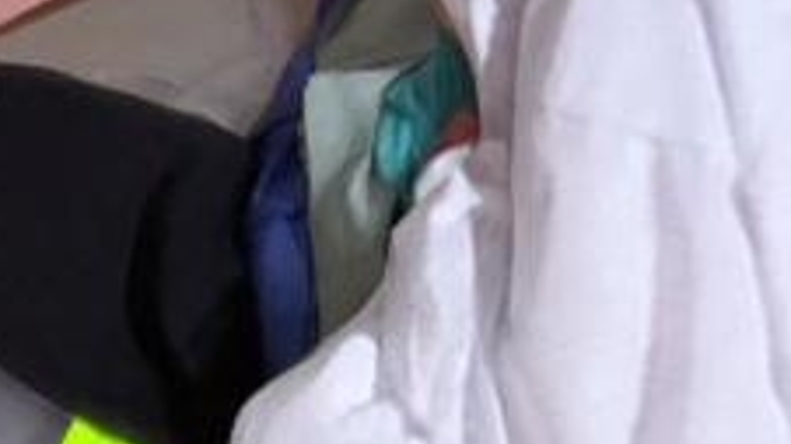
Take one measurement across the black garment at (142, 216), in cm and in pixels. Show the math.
True size ≈ 16.1 cm
Edge pixels: (45, 398), (199, 112)
Size in pixels = √((199 − 45)² + (398 − 112)²) = 325 px
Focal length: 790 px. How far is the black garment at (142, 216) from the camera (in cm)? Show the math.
Distance from the camera = focal length × true size / size in pixels = 790 × 16.1 / 325 = 39.1 cm
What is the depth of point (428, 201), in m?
0.263
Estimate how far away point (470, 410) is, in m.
0.229
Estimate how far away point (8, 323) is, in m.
0.371
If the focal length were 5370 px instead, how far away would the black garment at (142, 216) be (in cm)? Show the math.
Distance from the camera = focal length × true size / size in pixels = 5370 × 16.1 / 325 = 266.0 cm
